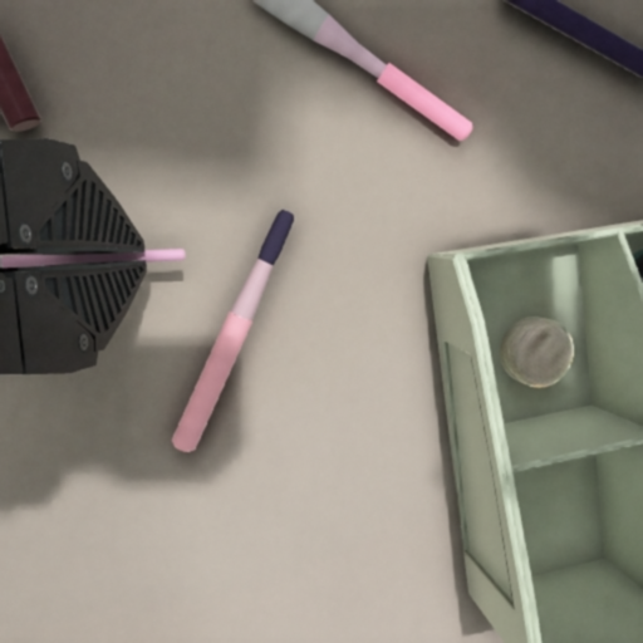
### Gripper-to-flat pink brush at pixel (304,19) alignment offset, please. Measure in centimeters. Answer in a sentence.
Relative to where the gripper currently aims, the flat pink brush at pixel (304,19) lies 6.6 cm to the right and 9.6 cm up.

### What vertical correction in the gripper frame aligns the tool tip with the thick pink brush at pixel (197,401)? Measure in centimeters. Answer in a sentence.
For the arm to point straight at the thick pink brush at pixel (197,401), its up/down shift in the gripper's own frame is 6.0 cm down.

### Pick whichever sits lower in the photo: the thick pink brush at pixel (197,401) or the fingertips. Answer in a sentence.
In the photo, the thick pink brush at pixel (197,401) appears lower than the fingertips.

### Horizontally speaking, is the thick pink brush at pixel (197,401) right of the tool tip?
Yes

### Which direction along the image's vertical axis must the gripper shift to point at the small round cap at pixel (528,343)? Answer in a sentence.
In the camera picture, the vertical way to aim at the small round cap at pixel (528,343) is down.

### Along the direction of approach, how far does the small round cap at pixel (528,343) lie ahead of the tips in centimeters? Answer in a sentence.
The forward distance from the fingertips along the gripper's axis to the small round cap at pixel (528,343) is 6.1 cm.

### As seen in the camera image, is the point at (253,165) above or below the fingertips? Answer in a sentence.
The point at (253,165) appears above the fingertips in the camera image.

